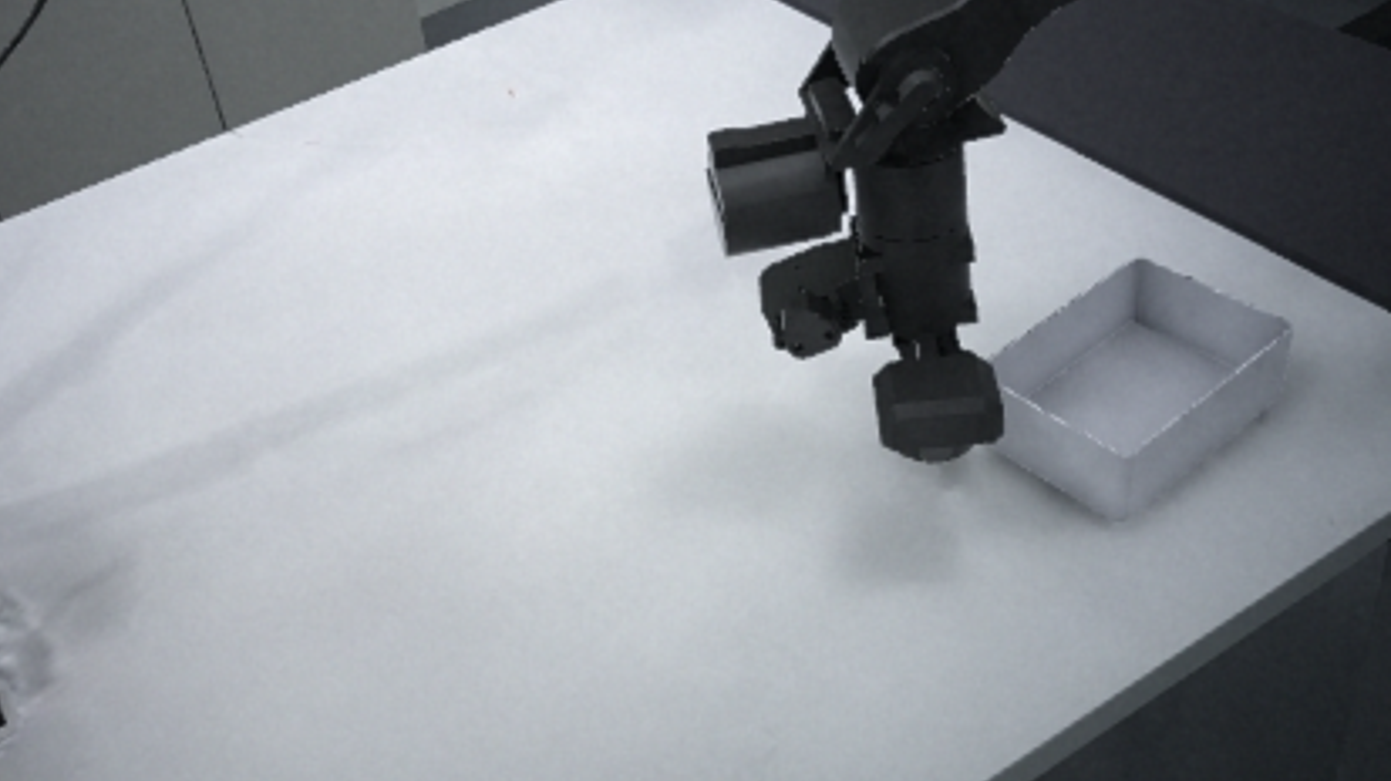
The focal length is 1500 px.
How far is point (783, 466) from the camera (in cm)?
91.4
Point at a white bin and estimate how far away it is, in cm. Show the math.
Location: (1200, 348)
Edges: (1023, 466), (1234, 296)
Apparent size = √((1234 − 1023)² + (466 − 296)²) = 271 px
Actual size ≈ 16.8 cm
Depth = focal length × actual size ÷ apparent size = 1500 × 16.8 ÷ 271 = 93.0 cm
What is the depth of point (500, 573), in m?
0.880
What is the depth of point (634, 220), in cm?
115.8
